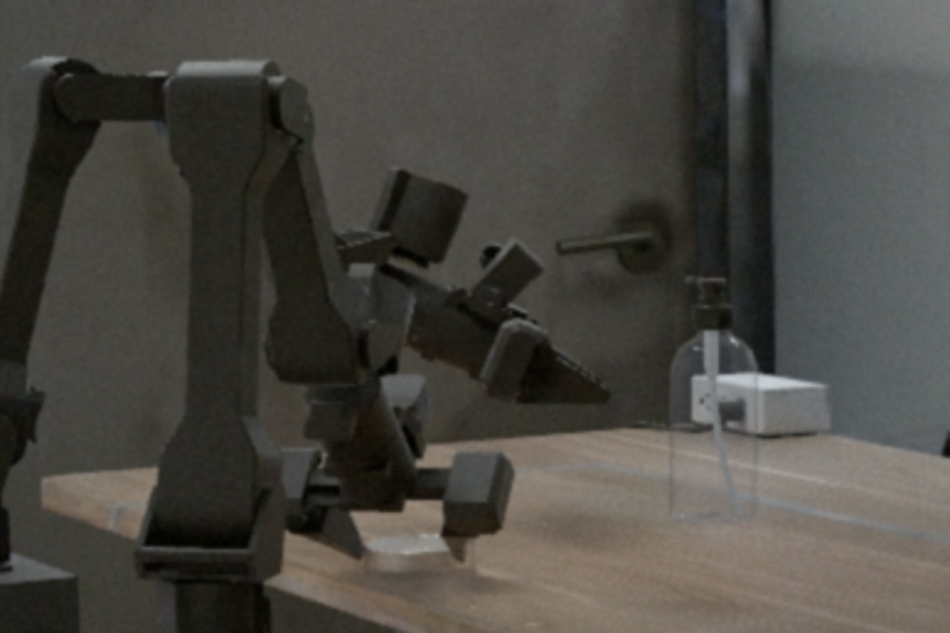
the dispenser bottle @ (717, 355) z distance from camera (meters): 3.24
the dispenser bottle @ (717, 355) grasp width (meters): 0.07
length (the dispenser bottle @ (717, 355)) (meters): 0.15
